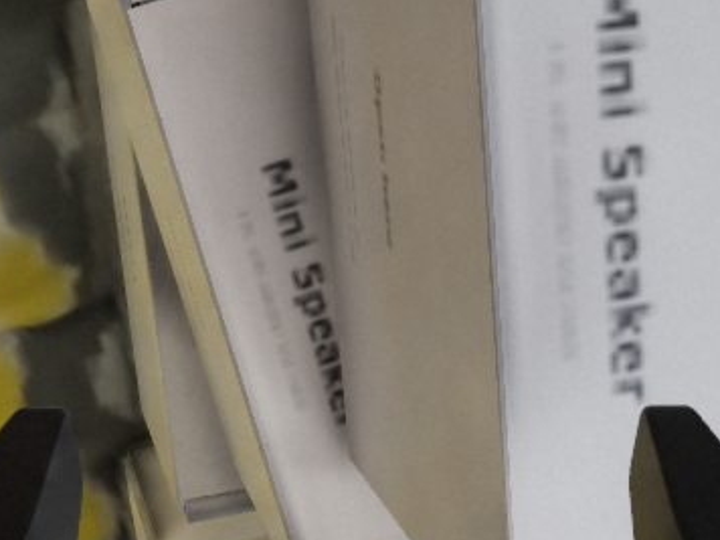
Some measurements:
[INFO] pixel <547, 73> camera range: 6 in
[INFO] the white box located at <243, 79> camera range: 9 in
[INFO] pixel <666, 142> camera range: 7 in
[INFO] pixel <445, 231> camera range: 7 in
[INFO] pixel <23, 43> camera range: 16 in
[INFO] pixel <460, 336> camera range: 7 in
